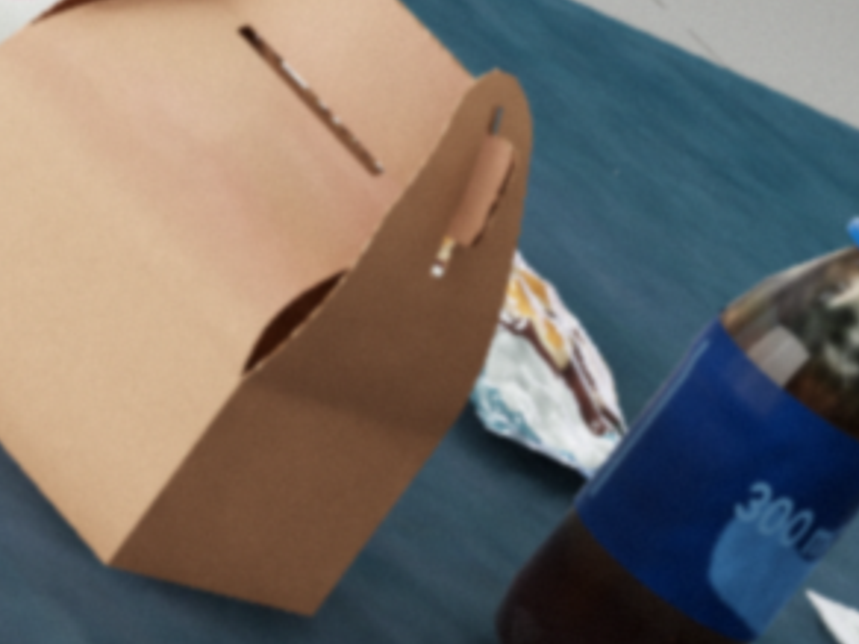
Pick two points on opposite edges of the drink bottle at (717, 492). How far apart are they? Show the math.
Actual size ≈ 5.7 cm
Endpoints: (632, 426), (815, 567)
Size in the image = √((815 - 632)² + (567 - 426)²) = 231 px
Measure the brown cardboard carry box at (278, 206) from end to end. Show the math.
Actual size ≈ 14.0 cm
Endpoints: (17, 463), (441, 47)
Size in the image = √((441 - 17)² + (463 - 47)²) = 594 px
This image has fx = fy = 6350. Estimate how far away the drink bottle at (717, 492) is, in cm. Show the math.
Distance from the camera = focal length × actual size / size in the image = 6350 × 5.7 / 231 = 156.7 cm
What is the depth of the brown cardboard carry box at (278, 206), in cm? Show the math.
Distance from the camera = focal length × actual size / size in the image = 6350 × 14.0 / 594 = 149.7 cm
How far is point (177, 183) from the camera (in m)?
1.486
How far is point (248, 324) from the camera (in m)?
1.456
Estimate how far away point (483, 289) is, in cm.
148.7
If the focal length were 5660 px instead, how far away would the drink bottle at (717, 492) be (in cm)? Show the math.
Distance from the camera = focal length × actual size / size in the image = 5660 × 5.7 / 231 = 139.7 cm
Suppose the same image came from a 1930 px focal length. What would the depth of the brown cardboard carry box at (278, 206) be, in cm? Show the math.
Distance from the camera = focal length × actual size / size in the image = 1930 × 14.0 / 594 = 45.5 cm
